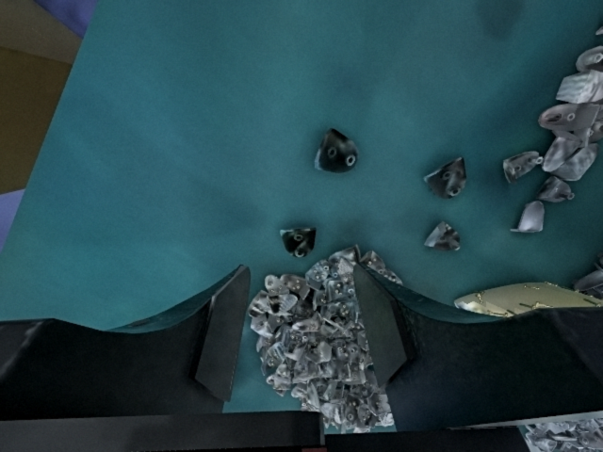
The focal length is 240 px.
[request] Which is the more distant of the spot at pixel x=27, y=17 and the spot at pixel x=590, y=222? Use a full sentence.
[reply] Ranking the spot at pixel x=27, y=17 and the spot at pixel x=590, y=222 by depth, the farther comes out as the spot at pixel x=27, y=17.
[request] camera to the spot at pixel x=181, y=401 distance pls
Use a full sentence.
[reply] From where the picture was taken, the spot at pixel x=181, y=401 is about 71 millimetres away.
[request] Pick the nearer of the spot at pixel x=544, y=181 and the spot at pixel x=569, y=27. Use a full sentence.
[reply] In this photo, of the spot at pixel x=544, y=181 and the spot at pixel x=569, y=27, the one closer to the camera is the spot at pixel x=569, y=27.
